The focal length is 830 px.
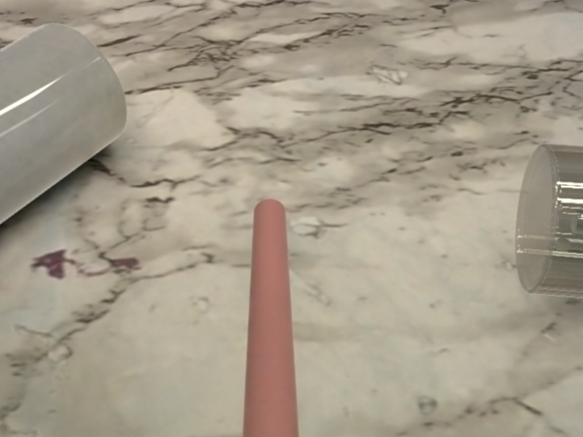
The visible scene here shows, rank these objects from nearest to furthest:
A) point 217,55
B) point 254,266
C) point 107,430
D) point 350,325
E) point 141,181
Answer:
1. point 254,266
2. point 107,430
3. point 350,325
4. point 141,181
5. point 217,55

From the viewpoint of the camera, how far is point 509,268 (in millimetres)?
199

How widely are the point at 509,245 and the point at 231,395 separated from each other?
7.9cm

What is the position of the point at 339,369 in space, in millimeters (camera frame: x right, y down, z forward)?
(10, 32, 177)

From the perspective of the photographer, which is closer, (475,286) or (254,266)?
(254,266)

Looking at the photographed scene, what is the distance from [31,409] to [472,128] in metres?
0.140

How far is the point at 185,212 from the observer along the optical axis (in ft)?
0.689

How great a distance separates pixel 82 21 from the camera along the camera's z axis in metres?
0.271

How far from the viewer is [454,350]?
0.182m

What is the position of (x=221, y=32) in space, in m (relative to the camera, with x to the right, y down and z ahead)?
(-0.022, -0.059, 0.268)

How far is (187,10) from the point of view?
0.907 ft

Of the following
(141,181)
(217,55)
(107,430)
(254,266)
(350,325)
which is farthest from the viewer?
(217,55)

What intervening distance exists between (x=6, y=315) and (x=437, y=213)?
107mm

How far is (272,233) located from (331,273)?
8.3 cm

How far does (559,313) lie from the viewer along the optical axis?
7.48 inches

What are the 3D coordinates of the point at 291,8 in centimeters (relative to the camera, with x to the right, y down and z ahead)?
(0.0, -6.9, 27.9)

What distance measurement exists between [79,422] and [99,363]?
1.5 cm

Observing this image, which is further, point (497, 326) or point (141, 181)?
point (141, 181)

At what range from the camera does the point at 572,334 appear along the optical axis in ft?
0.610

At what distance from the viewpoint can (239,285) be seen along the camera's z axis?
0.193 metres

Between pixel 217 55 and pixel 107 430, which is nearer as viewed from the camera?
pixel 107 430

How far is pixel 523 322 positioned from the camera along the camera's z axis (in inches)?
7.39

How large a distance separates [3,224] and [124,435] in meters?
0.070
